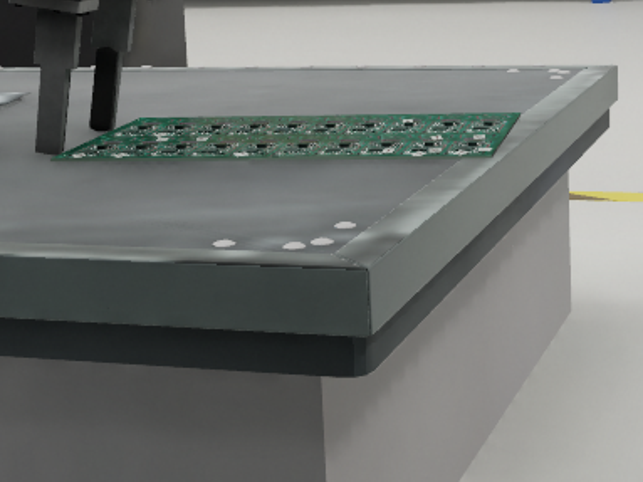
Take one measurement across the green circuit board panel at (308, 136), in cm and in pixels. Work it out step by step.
Actual size ≈ 22.0 cm
Opposite edges: (94, 138), (506, 135)
Apparent size = sqrt((506 - 94)^2 + (138 - 135)^2) = 412 px
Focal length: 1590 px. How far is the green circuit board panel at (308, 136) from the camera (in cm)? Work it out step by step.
Distance from the camera = focal length * actual size / apparent size = 1590 * 22.0 / 412 = 84.9 cm
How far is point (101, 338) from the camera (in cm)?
58.5
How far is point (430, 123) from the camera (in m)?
0.85
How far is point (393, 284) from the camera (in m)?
0.57
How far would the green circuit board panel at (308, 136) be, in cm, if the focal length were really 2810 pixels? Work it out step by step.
Distance from the camera = focal length * actual size / apparent size = 2810 * 22.0 / 412 = 150.0 cm
